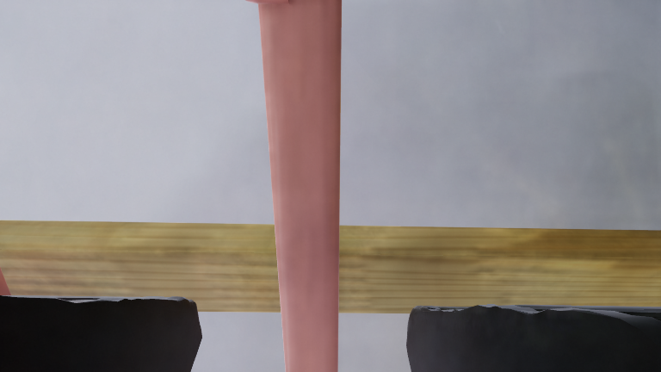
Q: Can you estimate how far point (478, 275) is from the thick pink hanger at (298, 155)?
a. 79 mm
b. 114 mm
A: b
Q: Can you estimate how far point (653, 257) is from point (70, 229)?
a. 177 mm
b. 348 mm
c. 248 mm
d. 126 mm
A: c
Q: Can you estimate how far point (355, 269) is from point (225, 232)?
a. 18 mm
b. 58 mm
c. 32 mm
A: b
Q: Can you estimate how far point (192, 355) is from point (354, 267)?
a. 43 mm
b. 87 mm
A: b
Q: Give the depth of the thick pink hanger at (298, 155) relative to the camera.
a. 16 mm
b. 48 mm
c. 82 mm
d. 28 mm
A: c
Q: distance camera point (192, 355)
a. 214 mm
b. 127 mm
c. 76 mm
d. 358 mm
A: c
